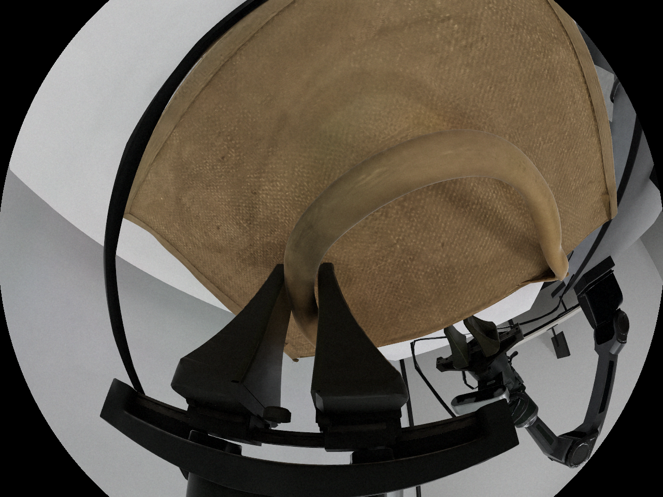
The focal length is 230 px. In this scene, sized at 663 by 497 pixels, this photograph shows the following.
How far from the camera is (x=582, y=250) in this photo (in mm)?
265

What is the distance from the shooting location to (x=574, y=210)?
0.329ft

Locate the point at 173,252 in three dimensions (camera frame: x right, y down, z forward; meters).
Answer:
(-0.152, 0.004, 0.184)

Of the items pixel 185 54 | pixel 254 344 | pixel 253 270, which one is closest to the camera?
pixel 254 344

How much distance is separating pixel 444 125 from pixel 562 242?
0.126 m

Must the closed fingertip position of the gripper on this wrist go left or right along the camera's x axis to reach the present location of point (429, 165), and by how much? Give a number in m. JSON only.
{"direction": "right", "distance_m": 0.037}

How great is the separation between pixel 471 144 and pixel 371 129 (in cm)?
8.4

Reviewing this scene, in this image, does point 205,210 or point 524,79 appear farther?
point 205,210

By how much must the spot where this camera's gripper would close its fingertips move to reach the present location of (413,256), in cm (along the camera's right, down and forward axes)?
(6.7, -1.1, 3.0)

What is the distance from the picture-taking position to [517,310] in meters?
0.650

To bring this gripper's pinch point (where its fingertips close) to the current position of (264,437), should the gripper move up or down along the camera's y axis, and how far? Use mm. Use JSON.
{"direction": "down", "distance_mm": 41}

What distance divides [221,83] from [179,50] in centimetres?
5.7

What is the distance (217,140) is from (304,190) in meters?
0.069

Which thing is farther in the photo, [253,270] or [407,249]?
[253,270]

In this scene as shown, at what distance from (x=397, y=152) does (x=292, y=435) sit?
0.085 metres

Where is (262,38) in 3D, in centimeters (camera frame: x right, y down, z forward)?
(-3.8, -11.7, 8.6)

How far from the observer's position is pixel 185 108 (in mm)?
107

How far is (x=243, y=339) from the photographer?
64 mm

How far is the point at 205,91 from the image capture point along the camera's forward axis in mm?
103

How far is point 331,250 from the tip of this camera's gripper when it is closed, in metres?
0.050

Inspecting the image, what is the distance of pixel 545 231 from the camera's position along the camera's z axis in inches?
2.85

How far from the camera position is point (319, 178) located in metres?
0.141

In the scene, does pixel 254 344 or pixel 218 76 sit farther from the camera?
pixel 218 76

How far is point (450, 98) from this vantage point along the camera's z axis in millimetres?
98

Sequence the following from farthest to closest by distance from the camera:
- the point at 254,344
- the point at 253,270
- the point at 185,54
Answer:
the point at 253,270, the point at 185,54, the point at 254,344

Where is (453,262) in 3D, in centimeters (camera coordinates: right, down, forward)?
(8.1, 0.9, 13.8)
